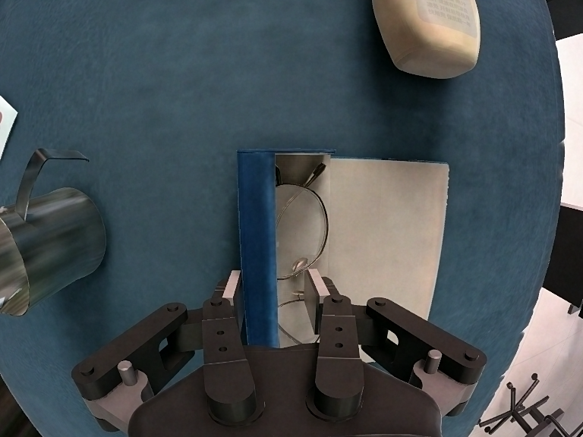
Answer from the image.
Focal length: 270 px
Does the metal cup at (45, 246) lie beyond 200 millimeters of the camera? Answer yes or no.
No.
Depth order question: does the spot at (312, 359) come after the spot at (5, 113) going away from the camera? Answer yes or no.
No.
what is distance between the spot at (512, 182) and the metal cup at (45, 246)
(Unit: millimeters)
323 millimeters.
